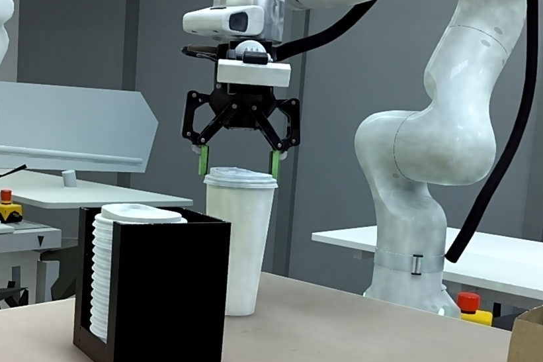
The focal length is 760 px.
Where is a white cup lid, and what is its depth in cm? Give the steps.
Location: (231, 173)
Opposite edges: (210, 173), (272, 178)
Apparent size = sqrt((272 - 210)^2 + (178 - 173)^2) = 62 px
Physical size: about 7.6 cm
Depth = focal length * physical size / apparent size = 760 * 7.6 / 62 = 93.2 cm
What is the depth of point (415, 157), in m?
1.155
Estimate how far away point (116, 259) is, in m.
0.679
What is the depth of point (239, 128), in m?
0.949
